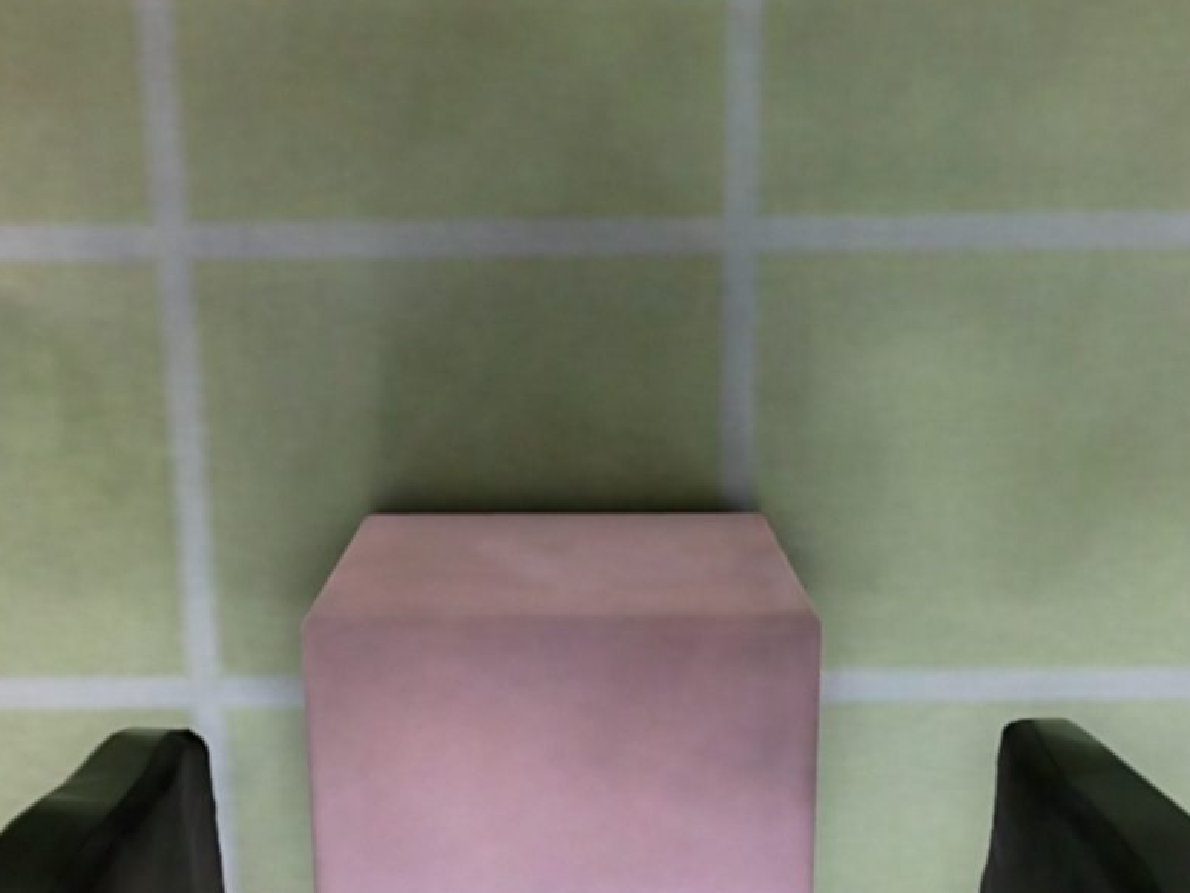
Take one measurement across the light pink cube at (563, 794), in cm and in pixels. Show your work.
Physical size ~ 3.5 cm
Opposite edges: (310, 794), (815, 794)
Size in pixels = 815 - 310 = 505 px
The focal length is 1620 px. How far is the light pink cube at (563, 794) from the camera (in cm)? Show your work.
Distance from the camera = focal length * physical size / size in pixels = 1620 * 3.5 / 505 = 11.2 cm
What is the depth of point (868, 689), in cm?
14.6
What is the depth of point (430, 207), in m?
0.14
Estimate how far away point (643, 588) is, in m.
0.12
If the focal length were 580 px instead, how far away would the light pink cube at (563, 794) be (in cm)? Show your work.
Distance from the camera = focal length * physical size / size in pixels = 580 * 3.5 / 505 = 4.0 cm
